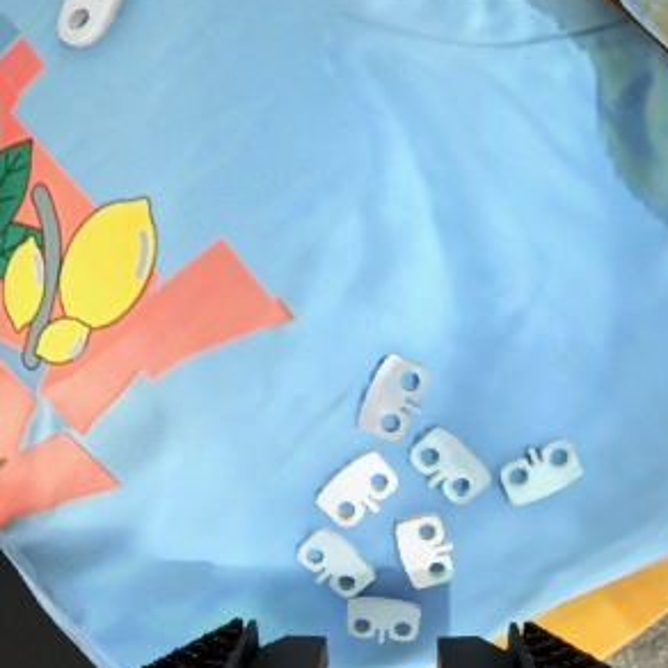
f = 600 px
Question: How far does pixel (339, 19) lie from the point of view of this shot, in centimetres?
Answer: 12.4 centimetres

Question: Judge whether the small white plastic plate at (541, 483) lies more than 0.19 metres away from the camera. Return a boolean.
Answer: False

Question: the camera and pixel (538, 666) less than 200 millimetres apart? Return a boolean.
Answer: True

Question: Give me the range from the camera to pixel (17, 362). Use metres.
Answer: 0.141 metres

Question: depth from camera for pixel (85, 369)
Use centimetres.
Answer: 13.9 centimetres

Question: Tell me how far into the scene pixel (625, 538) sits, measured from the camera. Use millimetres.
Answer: 123 millimetres

